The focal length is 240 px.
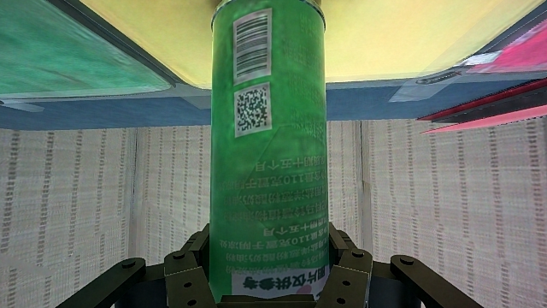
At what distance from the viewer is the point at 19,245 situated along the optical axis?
1.900 feet

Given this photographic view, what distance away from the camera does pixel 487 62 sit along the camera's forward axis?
0.219 metres

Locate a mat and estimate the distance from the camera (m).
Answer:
[524, 22], 0.161 m

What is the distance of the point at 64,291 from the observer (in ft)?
2.158

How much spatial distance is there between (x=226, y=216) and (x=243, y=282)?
29 mm

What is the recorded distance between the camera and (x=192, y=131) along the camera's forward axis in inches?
29.83

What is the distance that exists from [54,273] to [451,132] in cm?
115.0

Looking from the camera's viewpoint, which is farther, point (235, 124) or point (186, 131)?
point (186, 131)

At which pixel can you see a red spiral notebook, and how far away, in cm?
(536, 94), 30.0 cm

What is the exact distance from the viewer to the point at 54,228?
645mm

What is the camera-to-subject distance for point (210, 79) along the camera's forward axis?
261 millimetres

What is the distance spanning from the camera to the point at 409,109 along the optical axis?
1.314ft

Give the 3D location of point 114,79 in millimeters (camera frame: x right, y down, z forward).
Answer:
(-172, -80, 259)

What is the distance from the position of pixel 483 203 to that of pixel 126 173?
108.3cm

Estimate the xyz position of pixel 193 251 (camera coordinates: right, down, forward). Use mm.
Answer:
(-37, 45, 111)

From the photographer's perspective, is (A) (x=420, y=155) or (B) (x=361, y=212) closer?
(A) (x=420, y=155)

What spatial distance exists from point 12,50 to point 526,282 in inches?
36.82

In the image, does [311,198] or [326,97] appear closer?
[311,198]

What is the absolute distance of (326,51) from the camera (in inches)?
7.95
